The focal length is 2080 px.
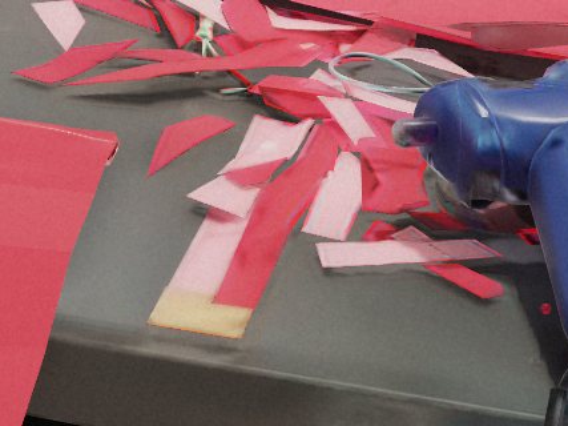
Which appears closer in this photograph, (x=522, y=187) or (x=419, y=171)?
(x=522, y=187)

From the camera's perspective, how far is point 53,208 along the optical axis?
55.3 centimetres

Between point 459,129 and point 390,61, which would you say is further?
point 390,61

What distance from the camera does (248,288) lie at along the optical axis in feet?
1.752

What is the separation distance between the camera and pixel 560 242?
1.693 feet

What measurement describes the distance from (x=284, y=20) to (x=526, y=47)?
0.086 m

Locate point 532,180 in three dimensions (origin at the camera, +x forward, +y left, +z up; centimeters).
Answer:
(54.3, -6.5, 0.8)

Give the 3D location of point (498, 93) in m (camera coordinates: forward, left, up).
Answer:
(0.557, -0.057, 0.032)

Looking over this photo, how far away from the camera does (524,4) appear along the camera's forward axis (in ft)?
2.279

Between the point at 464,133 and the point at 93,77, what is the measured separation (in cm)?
13.6

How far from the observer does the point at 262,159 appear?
59.2 centimetres

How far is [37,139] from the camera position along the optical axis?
593 mm

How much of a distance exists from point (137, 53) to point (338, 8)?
0.241ft

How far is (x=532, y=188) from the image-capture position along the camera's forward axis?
1.780 feet

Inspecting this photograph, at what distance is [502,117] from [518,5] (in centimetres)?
15.2

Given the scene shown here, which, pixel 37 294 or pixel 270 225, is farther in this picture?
pixel 270 225

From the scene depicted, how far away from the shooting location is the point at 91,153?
1.925ft

